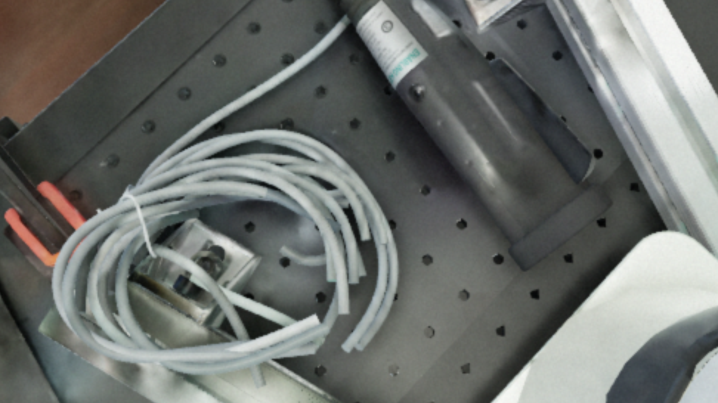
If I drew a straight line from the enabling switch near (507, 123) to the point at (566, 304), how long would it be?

9.7 cm.

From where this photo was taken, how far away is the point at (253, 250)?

41.8 cm.

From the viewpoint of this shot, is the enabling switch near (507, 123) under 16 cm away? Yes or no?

No.

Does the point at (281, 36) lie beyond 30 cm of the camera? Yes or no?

Yes.

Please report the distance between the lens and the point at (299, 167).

40.8 cm.

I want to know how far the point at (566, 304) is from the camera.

40.9 cm.

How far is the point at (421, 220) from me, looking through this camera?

41.8 cm.

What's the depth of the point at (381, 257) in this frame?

40.6 cm.

